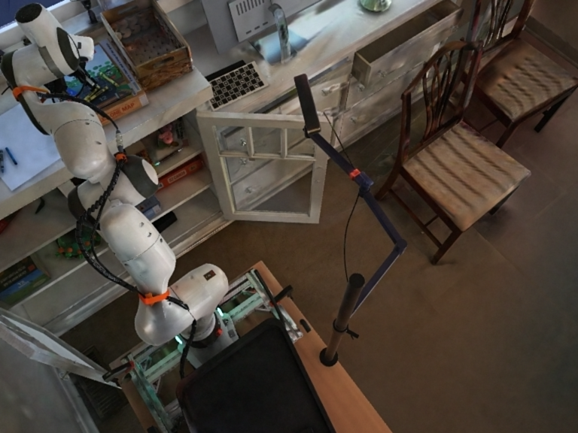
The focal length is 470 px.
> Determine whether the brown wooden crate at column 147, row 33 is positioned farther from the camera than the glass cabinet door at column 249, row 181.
No.
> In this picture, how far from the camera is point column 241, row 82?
Roughly 6.1 feet.
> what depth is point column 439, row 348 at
Roughly 7.6 feet.
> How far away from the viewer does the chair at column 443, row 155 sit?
Roughly 7.4 feet.
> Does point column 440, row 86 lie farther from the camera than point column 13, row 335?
Yes.
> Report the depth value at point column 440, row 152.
Roughly 7.5 feet.
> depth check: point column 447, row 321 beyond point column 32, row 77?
Yes.
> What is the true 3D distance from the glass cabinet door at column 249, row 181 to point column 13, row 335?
Roughly 3.7 feet.
